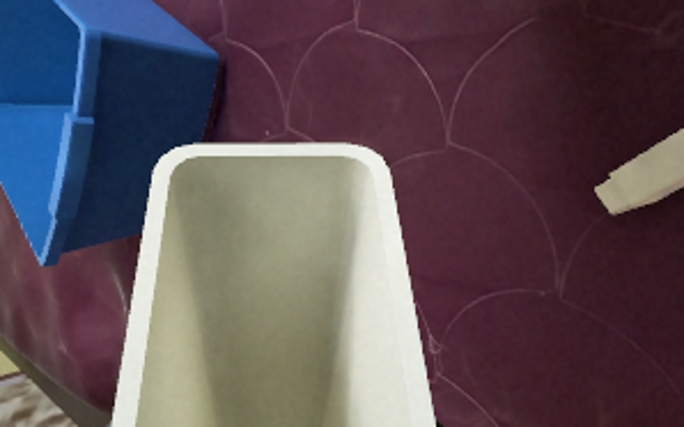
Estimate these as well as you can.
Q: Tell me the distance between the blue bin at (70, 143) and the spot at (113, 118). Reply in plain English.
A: The vector from the blue bin at (70, 143) to the spot at (113, 118) has a length of 49 mm.
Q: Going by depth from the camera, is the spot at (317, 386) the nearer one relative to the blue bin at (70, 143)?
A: yep
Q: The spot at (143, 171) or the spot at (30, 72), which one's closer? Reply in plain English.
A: Comparing how far the spot at (30, 72) and the spot at (143, 171) are from the camera, the nearer is the spot at (143, 171).
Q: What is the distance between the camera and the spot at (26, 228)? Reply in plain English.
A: In this image, the depth of the spot at (26, 228) is roughly 576 mm.
